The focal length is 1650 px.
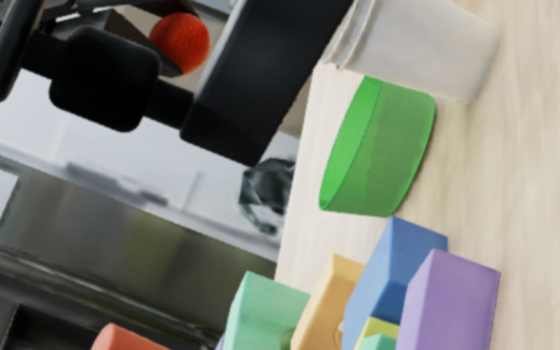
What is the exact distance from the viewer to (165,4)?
1.156 m

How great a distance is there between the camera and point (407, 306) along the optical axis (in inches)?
34.19

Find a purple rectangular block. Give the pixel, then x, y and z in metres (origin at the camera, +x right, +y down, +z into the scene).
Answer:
(449, 307), at (0.086, 0.068, 0.840)

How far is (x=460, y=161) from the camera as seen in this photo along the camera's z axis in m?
1.055

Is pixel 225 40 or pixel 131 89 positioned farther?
pixel 131 89

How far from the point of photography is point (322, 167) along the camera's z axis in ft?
5.343

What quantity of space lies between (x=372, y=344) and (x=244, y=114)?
18.59 inches

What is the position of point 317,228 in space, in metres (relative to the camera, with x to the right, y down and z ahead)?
(0.034, 0.049, 1.514)

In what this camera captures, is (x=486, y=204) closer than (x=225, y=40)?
No

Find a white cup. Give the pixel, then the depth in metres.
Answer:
(425, 61), 1.065 metres

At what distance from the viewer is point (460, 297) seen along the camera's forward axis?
2.776ft

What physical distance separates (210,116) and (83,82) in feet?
0.123

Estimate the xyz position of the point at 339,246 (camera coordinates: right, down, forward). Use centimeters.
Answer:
(4.9, 5.9, 136.5)

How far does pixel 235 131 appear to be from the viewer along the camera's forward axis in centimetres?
46.9

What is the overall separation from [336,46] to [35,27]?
59.0 cm

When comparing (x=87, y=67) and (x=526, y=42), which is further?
(x=526, y=42)

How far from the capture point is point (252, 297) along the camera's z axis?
1241 mm

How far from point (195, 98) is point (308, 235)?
3.564 ft

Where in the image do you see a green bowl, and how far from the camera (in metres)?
(388, 132), 1.156 metres

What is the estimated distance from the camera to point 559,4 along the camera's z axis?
0.963 metres
